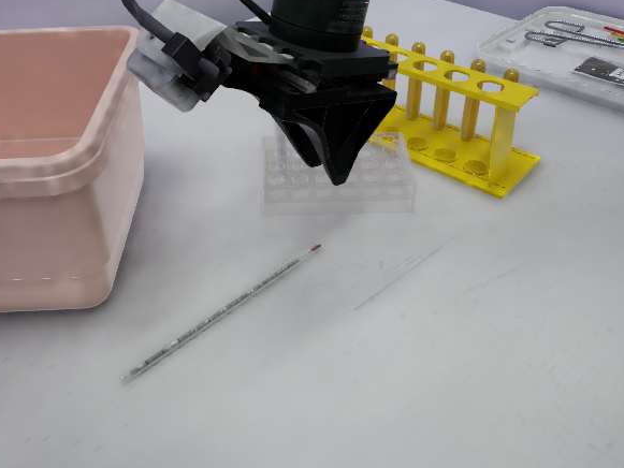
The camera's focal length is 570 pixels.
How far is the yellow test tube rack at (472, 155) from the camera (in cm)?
52.2
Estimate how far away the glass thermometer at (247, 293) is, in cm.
42.1
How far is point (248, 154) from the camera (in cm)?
58.0
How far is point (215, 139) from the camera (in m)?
0.606
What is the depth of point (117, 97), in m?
0.389
